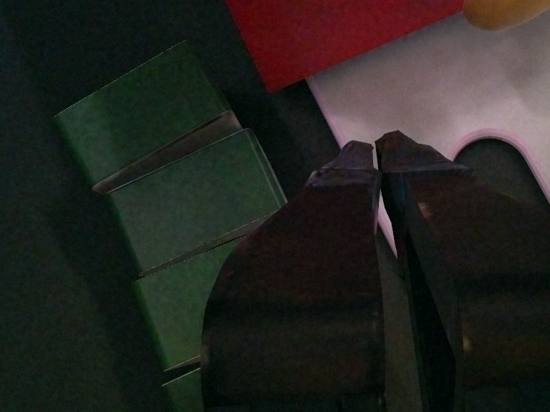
> Does point (225, 124) appear on the left or right relative to the tool tip?
Pretty sure it's left.
> Does point (157, 176) appear on the left or right relative to the tool tip?
Pretty sure it's left.
> Along the approach vector, what's the offset from the TCP to point (157, 176)?
Roughly 1.0 centimetres ahead of the tips.
> How far to go forward till I'm level with point (225, 124)?
Still 2.4 centimetres.
